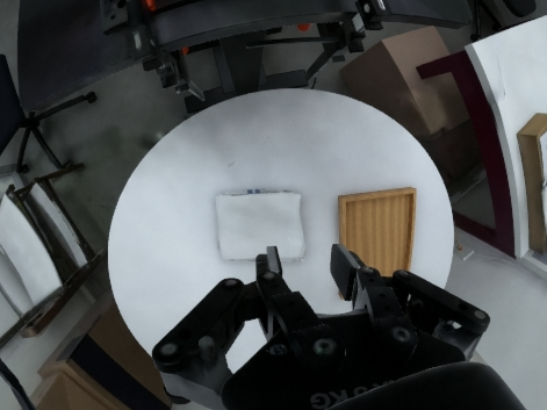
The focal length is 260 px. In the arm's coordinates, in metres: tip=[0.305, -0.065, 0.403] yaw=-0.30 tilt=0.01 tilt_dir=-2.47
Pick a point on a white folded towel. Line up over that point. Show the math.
White folded towel: at (235, 211)
Going straight down, the gripper lands at: (269, 180)
Offset right in the picture ≈ -0.066 m
Offset up in the picture ≈ -0.059 m
Picture right, in the arm's axes = (cos(yaw), sin(yaw)) = (cos(-0.30), sin(-0.30)) = (0.955, -0.296)
Picture up, in the arm's axes = (-sin(yaw), cos(yaw)) = (0.296, 0.955)
Move = offset right × picture right + offset up × picture up = -0.066 × (0.955, -0.296) + (-0.059) × (0.296, 0.955) = (-0.080, -0.037) m
Goal = tip + move = (0.305, -0.065) + (-0.080, -0.037) = (0.225, -0.102) m
Length of the move = √((-0.080)² + (-0.037)²) = 0.088 m
Lined up before the move (within 0.02 m)? 0.088 ≥ 0.02, so no
